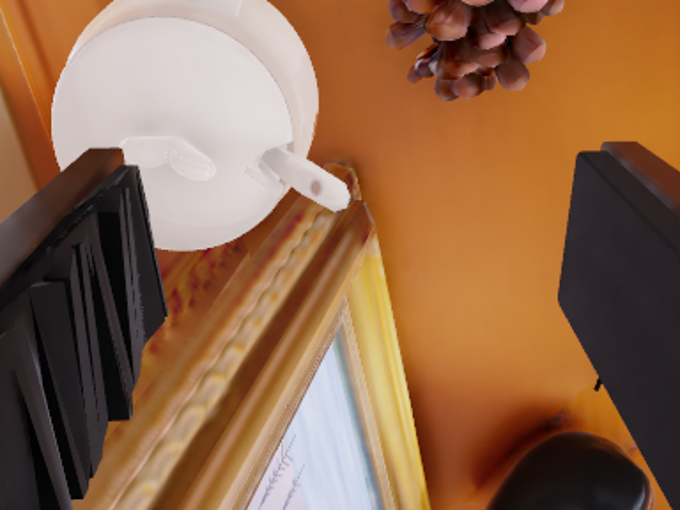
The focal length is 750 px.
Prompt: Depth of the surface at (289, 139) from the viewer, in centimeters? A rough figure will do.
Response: 23 cm.

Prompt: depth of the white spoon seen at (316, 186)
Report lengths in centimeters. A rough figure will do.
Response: 22 cm.

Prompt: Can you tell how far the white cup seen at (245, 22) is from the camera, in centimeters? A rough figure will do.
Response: 23 cm.

